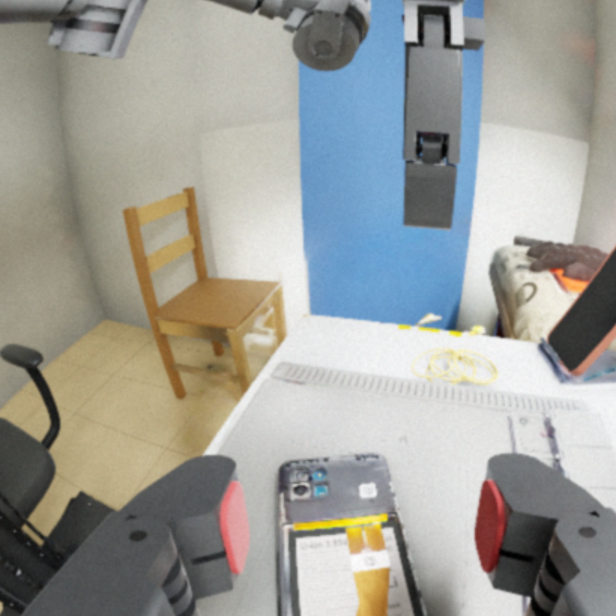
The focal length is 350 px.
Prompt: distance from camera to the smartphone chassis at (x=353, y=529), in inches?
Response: 6.8in

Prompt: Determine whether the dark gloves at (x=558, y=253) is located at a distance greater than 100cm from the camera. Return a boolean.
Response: false

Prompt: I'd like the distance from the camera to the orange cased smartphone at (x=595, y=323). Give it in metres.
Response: 0.258m

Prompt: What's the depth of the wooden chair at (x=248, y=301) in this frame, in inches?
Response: 56.3in

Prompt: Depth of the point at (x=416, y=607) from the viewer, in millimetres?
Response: 125mm

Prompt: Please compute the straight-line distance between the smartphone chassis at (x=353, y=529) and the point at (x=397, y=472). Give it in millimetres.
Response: 57mm

